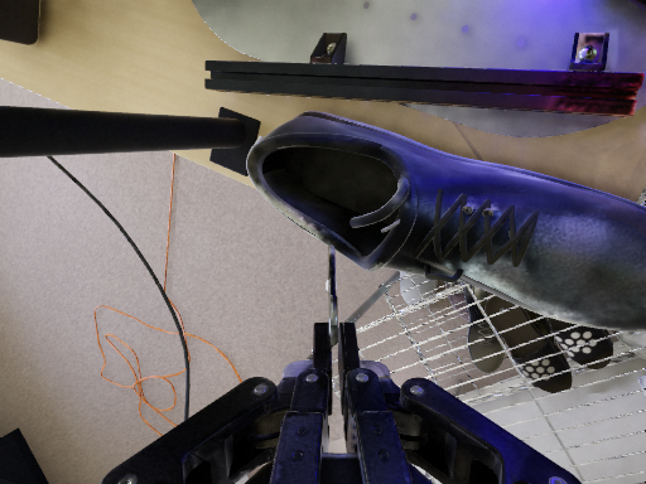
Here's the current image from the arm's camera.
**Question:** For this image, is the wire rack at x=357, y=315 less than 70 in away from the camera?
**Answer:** Yes

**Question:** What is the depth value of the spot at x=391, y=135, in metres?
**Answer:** That's 0.326 m.

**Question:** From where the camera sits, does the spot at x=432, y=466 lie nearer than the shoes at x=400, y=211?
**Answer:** Yes

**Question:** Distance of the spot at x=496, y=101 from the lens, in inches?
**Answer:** Around 11.4 in.

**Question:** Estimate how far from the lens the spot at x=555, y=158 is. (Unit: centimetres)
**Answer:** Maybe 30.9 cm.

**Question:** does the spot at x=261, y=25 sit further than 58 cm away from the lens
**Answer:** No

